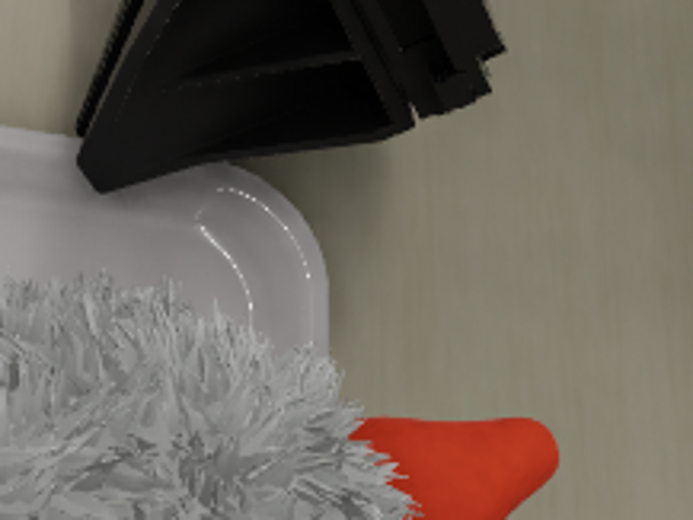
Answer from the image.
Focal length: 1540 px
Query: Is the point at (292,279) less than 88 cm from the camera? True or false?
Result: true
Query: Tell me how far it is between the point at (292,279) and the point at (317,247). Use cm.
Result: I get 1.1 cm.
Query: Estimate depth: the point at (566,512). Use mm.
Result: Somewhere near 390 mm.
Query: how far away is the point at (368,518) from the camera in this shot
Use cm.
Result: The point at (368,518) sits about 19.9 cm away.
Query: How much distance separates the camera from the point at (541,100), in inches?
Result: Close to 17.5 in.
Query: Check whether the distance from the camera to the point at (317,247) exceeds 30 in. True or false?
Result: false
